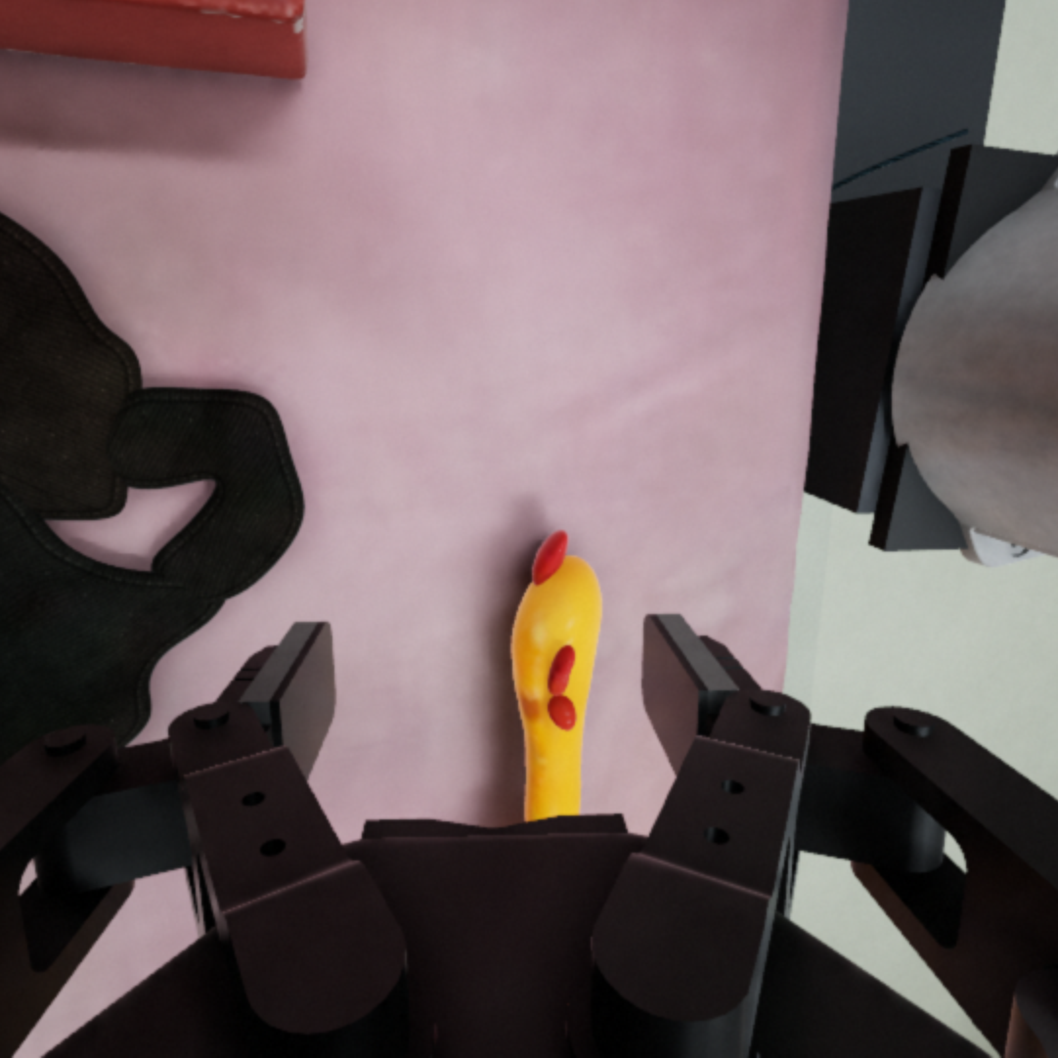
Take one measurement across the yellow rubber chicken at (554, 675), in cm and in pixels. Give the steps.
Actual span ≈ 3.0 cm
Opposite edges: (512, 671), (590, 680)
Span in the image = sqrt((590 - 512)^2 + (680 - 671)^2) = 79 px
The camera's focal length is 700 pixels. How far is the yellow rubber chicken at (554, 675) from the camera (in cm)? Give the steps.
Distance = focal length * actual span / span in the image = 700 * 3.0 / 79 = 26.6 cm
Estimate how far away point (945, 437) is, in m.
0.290
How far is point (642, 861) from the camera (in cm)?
6.4
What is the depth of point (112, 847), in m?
0.096
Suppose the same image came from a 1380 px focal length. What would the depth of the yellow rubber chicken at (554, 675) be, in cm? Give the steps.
Distance = focal length * actual span / span in the image = 1380 * 3.0 / 79 = 52.4 cm
